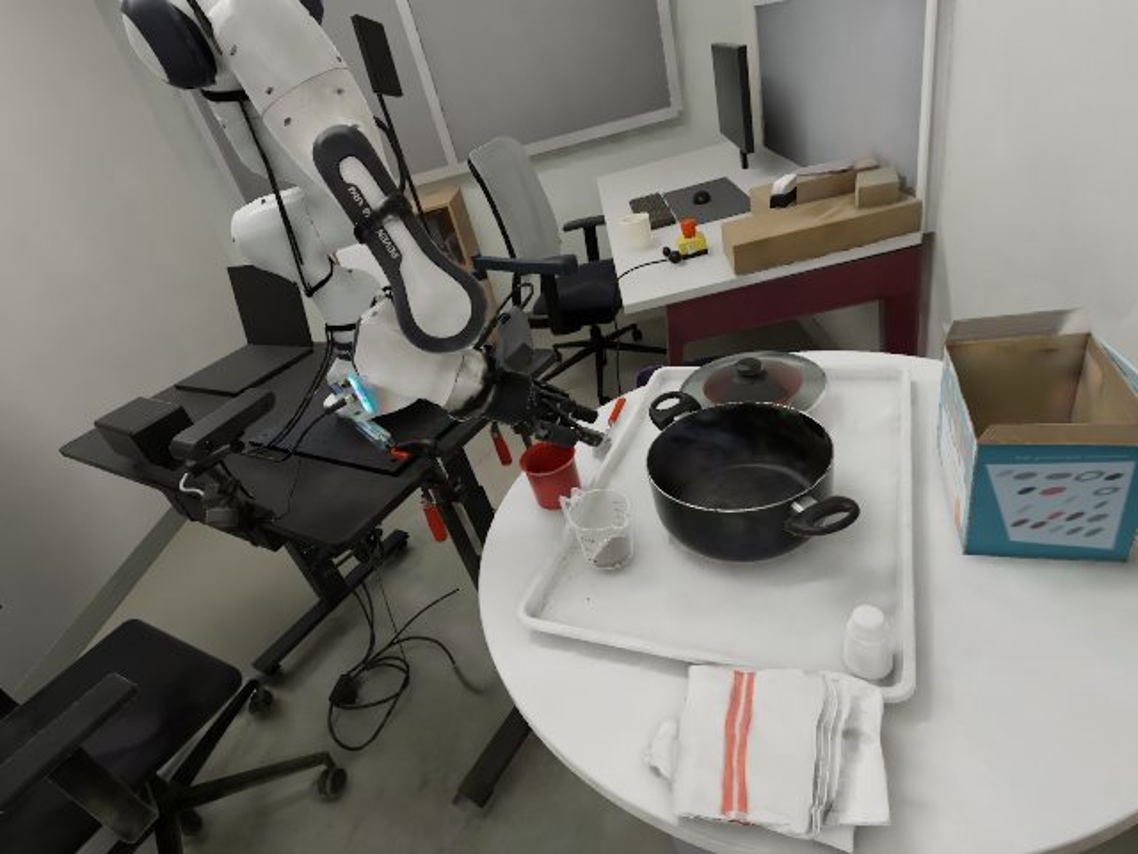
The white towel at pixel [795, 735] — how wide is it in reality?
176 mm
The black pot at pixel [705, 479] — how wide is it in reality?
249 mm
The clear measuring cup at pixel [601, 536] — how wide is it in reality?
75 mm
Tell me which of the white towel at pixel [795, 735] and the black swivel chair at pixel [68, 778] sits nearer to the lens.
the white towel
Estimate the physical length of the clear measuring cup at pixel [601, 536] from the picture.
106 mm
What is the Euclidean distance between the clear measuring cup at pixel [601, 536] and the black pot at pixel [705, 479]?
238 mm
